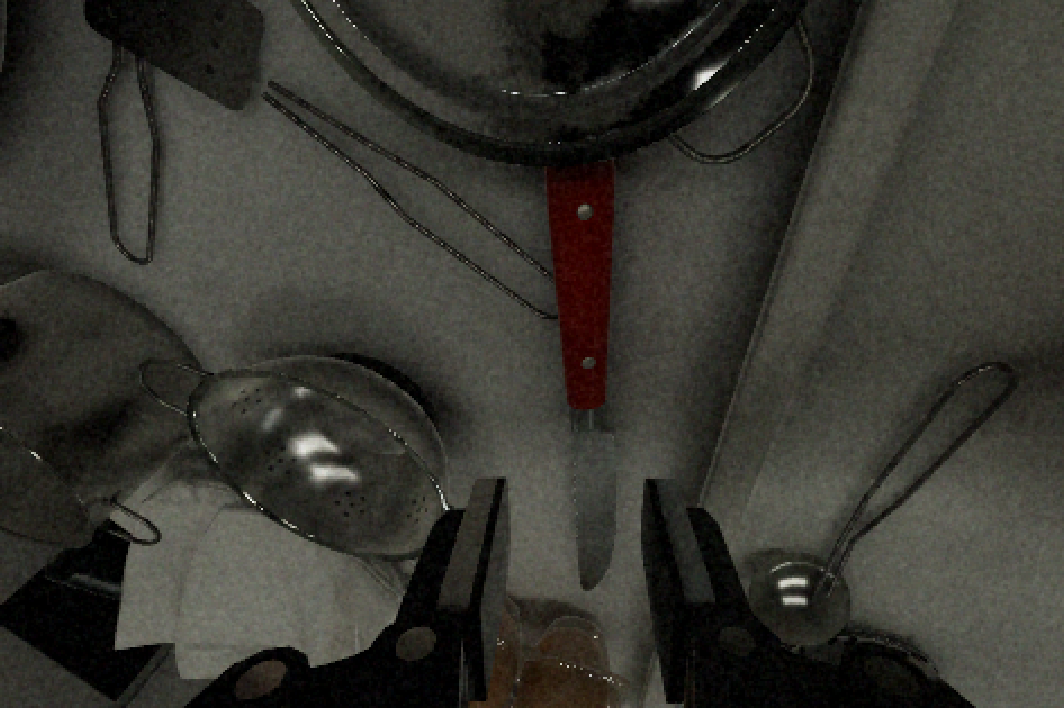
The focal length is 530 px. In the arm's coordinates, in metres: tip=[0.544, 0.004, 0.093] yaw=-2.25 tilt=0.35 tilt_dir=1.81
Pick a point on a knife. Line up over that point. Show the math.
Knife: at (594, 461)
Going straight down, the gripper lands at: (621, 339)
Offset right in the picture: about -0.006 m
Offset up in the picture: about -0.054 m
Picture right, in the arm's axes = (cos(yaw), sin(yaw)) = (cos(-2.25), sin(-2.25)) = (-0.628, -0.778)
Picture up, in the arm's axes = (-sin(yaw), cos(yaw)) = (0.778, -0.628)
Move = offset right * picture right + offset up * picture up = -0.006 * (-0.628, -0.778) + (-0.054) * (0.778, -0.628) = (-0.038, 0.039) m
Goal = tip + move = (0.544, 0.004) + (-0.038, 0.039) = (0.506, 0.043) m
Distance to move = sqrt((-0.038)^2 + 0.039^2) = 0.054 m
Lined up before moving (within 0.02 m)? 0.054 >= 0.02, so no
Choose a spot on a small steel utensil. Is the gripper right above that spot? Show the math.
Small steel utensil: at (795, 616)
Going straight down, the gripper lands at: (621, 339)
Offset right in the picture: about 0.079 m
Offset up in the picture: about -0.112 m
Picture right, in the arm's axes = (cos(yaw), sin(yaw)) = (cos(-2.25), sin(-2.25)) = (-0.628, -0.778)
Picture up, in the arm's axes = (-sin(yaw), cos(yaw)) = (0.778, -0.628)
Move = offset right * picture right + offset up * picture up = 0.079 * (-0.628, -0.778) + (-0.112) * (0.778, -0.628) = (-0.137, 0.009) m
Goal = tip + move = (0.544, 0.004) + (-0.137, 0.009) = (0.407, 0.013) m
Distance to move = sqrt((-0.137)^2 + 0.009^2) = 0.137 m
Lined up (within 0.02 m)? 0.137 >= 0.02, so no
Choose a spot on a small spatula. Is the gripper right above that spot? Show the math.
Small spatula: at (203, 3)
Going straight down, the gripper lands at: (621, 339)
Offset right in the picture: about -0.111 m
Offset up in the picture: about 0.090 m
Picture right, in the arm's axes = (cos(yaw), sin(yaw)) = (cos(-2.25), sin(-2.25)) = (-0.628, -0.778)
Picture up, in the arm's axes = (-sin(yaw), cos(yaw)) = (0.778, -0.628)
Move = offset right * picture right + offset up * picture up = -0.111 * (-0.628, -0.778) + 0.090 * (0.778, -0.628) = (0.140, 0.030) m
Goal = tip + move = (0.544, 0.004) + (0.140, 0.030) = (0.684, 0.034) m
Distance to move = sqrt(0.140^2 + 0.030^2) = 0.143 m
Lined up (within 0.02 m)? 0.143 >= 0.02, so no
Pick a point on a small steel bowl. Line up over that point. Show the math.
Small steel bowl: at (385, 479)
Going straight down, the gripper lands at: (621, 339)
Offset right in the picture: about -0.097 m
Offset up in the picture: about -0.081 m
Picture right, in the arm's axes = (cos(yaw), sin(yaw)) = (cos(-2.25), sin(-2.25)) = (-0.628, -0.778)
Picture up, in the arm's axes = (-sin(yaw), cos(yaw)) = (0.778, -0.628)
Move = offset right * picture right + offset up * picture up = -0.097 * (-0.628, -0.778) + (-0.081) * (0.778, -0.628) = (-0.002, 0.126) m
Goal = tip + move = (0.544, 0.004) + (-0.002, 0.126) = (0.542, 0.130) m
Distance to move = sqrt((-0.002)^2 + 0.126^2) = 0.126 m
Lined up before moving (within 0.02 m)? 0.126 >= 0.02, so no
